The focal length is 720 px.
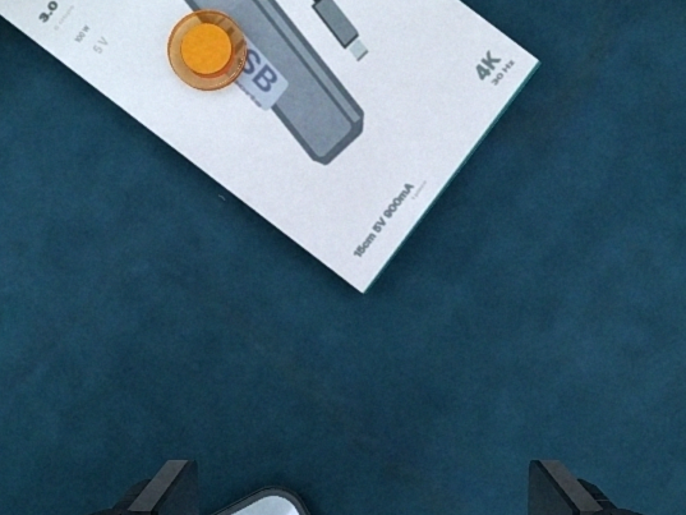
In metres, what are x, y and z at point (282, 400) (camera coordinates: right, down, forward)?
(-0.025, 0.059, 0.294)

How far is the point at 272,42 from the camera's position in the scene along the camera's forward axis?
0.903ft

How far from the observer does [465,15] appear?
10.76 inches

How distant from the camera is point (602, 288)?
29.1 centimetres

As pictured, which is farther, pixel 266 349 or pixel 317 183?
pixel 266 349

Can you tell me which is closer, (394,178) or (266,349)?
(394,178)

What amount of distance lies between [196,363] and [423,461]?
0.102m

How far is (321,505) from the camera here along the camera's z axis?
292mm

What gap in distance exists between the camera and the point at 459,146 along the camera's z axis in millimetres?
272

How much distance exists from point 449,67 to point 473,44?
13 mm

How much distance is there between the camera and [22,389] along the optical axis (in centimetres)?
29.7

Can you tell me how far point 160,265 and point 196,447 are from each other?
0.077 m

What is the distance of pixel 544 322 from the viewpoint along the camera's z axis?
0.956 ft

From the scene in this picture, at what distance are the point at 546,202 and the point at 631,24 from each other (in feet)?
0.265

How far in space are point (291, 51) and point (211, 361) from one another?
0.418 ft

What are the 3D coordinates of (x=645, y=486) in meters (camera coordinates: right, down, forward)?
(0.124, 0.093, 0.288)

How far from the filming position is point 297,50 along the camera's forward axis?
0.275 m

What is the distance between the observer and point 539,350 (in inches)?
11.46

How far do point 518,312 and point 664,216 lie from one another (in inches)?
2.82

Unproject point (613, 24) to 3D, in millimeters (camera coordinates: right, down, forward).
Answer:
(111, -95, 295)
